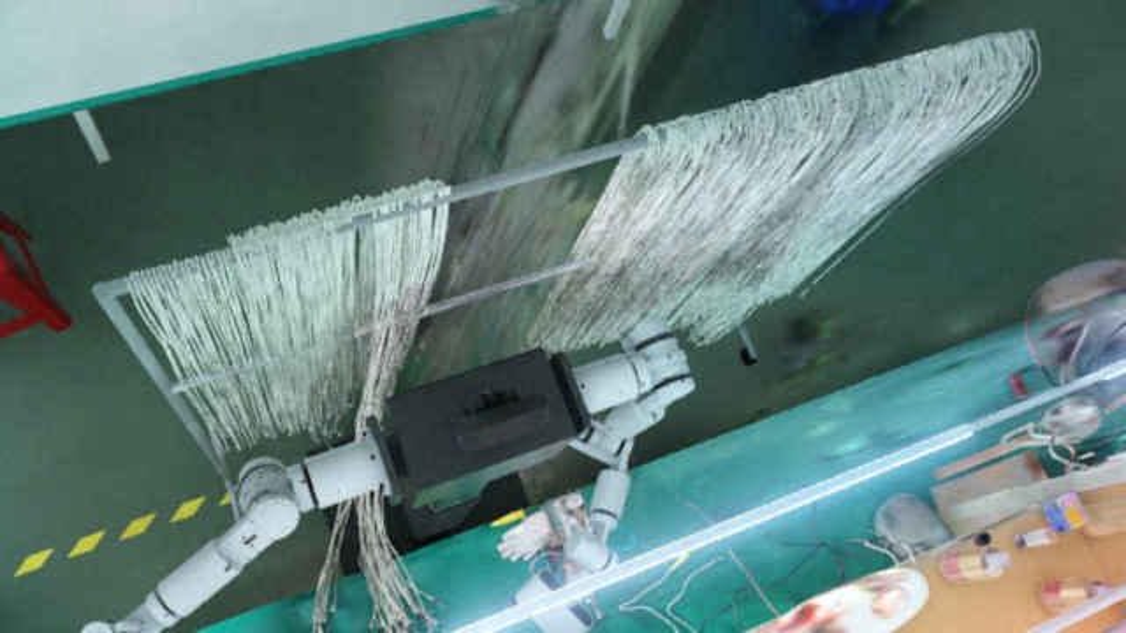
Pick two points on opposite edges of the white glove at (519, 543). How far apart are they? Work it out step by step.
True span ≈ 15.8 cm
Opposite edges: (504, 559), (547, 516)
Apparent span = √((547 - 504)² + (559 - 516)²) = 61 px
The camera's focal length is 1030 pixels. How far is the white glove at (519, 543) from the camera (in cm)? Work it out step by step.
Depth = focal length × true span / apparent span = 1030 × 15.8 / 61 = 266.8 cm
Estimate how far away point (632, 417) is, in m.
2.12
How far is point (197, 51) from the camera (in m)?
2.84
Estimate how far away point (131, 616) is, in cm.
175.5
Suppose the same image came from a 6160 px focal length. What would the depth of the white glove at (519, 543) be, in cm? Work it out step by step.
Depth = focal length × true span / apparent span = 6160 × 15.8 / 61 = 1595.5 cm
